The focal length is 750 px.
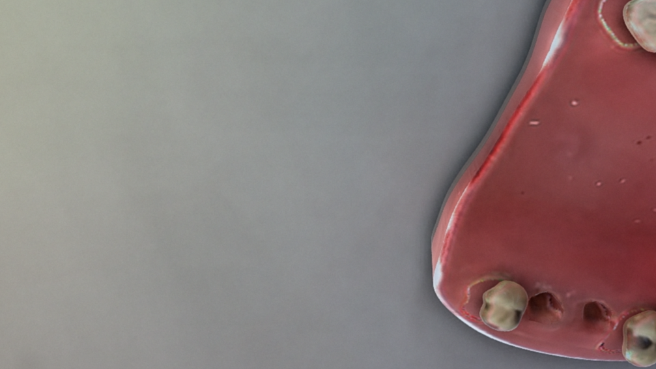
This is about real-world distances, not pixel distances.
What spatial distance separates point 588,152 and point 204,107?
0.080 meters

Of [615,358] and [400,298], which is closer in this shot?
[615,358]

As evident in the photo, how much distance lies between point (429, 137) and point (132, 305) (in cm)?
8.4

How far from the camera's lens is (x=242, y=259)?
0.178 metres

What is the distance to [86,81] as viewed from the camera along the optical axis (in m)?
0.166

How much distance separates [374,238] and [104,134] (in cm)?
6.6

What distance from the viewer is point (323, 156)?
16.7cm

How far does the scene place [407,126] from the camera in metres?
0.162

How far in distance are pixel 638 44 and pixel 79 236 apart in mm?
129

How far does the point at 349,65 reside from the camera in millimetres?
159

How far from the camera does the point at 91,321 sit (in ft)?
0.622

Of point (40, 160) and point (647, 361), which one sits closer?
point (647, 361)

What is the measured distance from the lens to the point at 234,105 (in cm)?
16.5

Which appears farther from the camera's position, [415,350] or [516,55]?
[415,350]

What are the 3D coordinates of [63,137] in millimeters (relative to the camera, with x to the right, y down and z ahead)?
(-60, -11, 172)

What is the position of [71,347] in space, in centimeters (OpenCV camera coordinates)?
(-6.6, 4.2, 19.3)

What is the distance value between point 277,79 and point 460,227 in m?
0.050

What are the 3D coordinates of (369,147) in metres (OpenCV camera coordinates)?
(0.009, -0.008, 0.165)

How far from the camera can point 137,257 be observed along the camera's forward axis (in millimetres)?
181

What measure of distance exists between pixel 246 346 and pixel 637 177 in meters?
0.099

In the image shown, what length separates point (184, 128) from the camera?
16.8cm
